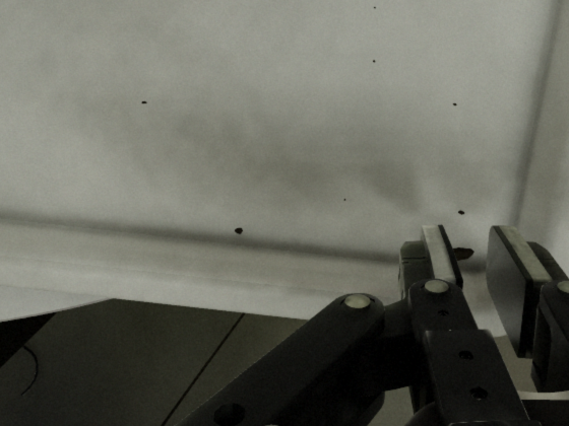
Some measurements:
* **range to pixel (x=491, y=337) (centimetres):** 9.4
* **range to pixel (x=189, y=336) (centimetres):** 110.8
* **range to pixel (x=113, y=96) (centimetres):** 19.5
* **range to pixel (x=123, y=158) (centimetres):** 20.3
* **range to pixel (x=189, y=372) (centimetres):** 114.0
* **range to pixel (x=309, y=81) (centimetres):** 18.3
